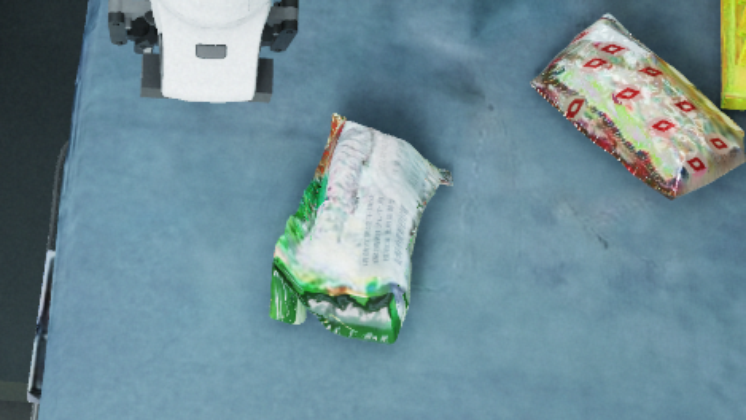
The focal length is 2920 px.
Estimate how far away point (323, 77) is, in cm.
224.3
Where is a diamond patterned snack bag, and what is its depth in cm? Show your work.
Position in the image: (624, 113)
Opposite edges: (567, 44), (715, 179)
Apparent size = sqrt((715 - 567)^2 + (179 - 44)^2) = 200 px
Physical size: about 15.6 cm
Depth = focal length * physical size / apparent size = 2920 * 15.6 / 200 = 227.8 cm
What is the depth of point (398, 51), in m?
2.26
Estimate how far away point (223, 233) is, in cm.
215.9
